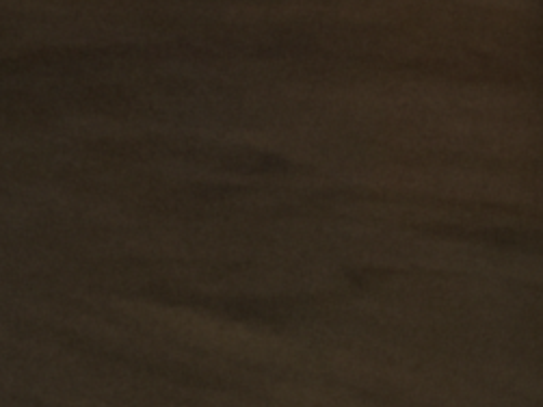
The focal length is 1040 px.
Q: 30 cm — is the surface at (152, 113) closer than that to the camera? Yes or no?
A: No
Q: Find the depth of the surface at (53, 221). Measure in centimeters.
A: Around 35.7 cm
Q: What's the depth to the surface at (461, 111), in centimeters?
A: Around 34.9 cm
